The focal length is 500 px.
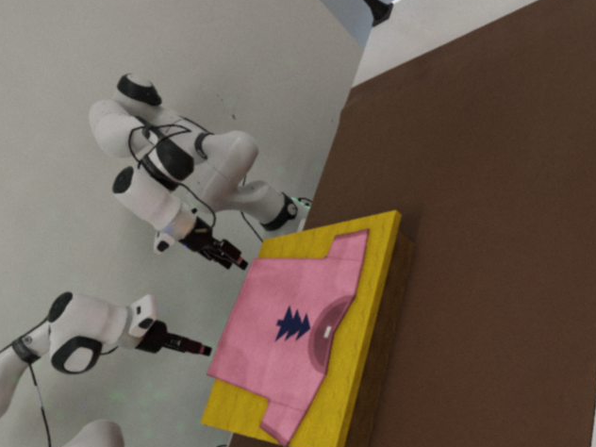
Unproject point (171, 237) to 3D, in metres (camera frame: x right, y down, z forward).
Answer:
(-0.289, 0.033, 1.145)

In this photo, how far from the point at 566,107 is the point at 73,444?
125.6cm

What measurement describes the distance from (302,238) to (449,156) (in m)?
0.383

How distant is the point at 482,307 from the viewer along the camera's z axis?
2.891ft

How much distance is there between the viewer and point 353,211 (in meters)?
1.303

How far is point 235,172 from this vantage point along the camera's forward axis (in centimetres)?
140.1

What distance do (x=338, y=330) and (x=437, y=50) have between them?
85.1 centimetres

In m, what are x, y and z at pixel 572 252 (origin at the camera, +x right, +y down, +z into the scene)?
(0.446, 0.048, 0.815)

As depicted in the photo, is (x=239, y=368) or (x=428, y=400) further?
(x=239, y=368)

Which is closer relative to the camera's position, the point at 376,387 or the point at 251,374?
the point at 376,387

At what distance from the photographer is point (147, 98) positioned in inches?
57.00

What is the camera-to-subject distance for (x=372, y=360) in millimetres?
937

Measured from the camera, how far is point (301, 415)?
2.962 feet

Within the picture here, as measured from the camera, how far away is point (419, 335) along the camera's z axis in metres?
0.947

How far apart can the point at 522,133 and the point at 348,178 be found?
1.581 ft

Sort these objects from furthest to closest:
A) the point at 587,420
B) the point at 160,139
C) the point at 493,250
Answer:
1. the point at 160,139
2. the point at 493,250
3. the point at 587,420

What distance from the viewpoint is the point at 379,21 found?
5.623 ft
